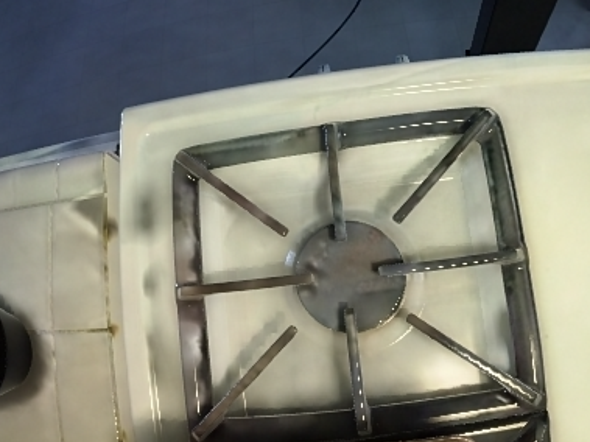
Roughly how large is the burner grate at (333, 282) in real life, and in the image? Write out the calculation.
Physical size ~ 25.4 cm
Endpoints: (176, 300), (528, 260)
Size in the image = sqrt((528 - 176)**2 + (300 - 260)**2) = 354 px
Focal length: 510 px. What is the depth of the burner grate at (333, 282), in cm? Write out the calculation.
Depth = focal length * physical size / size in the image = 510 * 25.4 / 354 = 36.6 cm
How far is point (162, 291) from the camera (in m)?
0.368
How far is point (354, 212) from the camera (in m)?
0.393
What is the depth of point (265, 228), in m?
0.402
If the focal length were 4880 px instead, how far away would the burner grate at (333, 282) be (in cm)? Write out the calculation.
Depth = focal length * physical size / size in the image = 4880 * 25.4 / 354 = 350.1 cm
